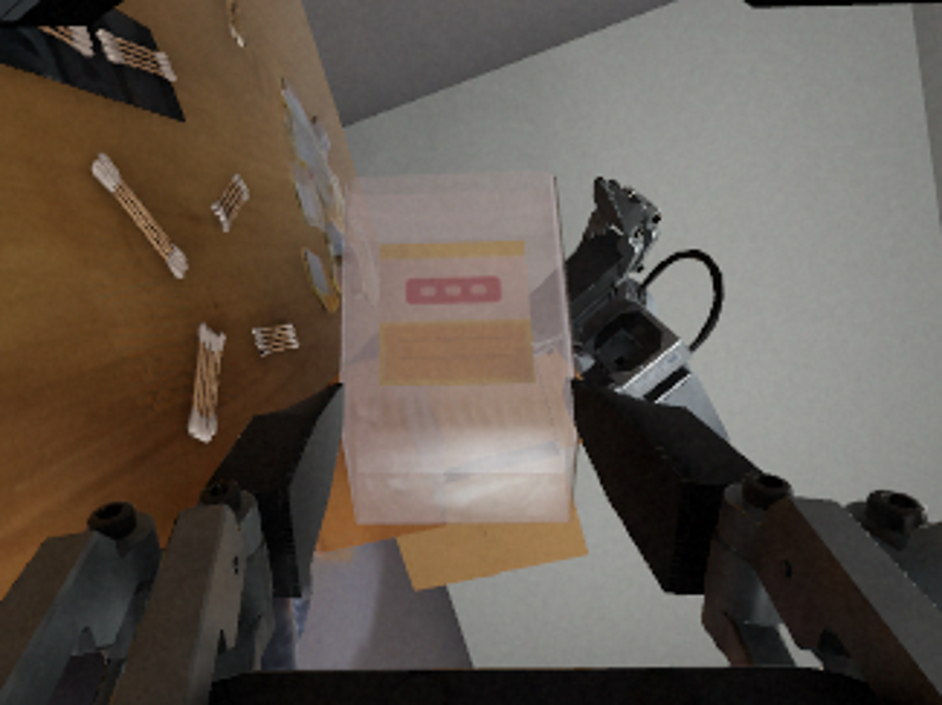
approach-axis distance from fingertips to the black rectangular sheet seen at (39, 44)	12.8 cm.
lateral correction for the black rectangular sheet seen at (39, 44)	Left.
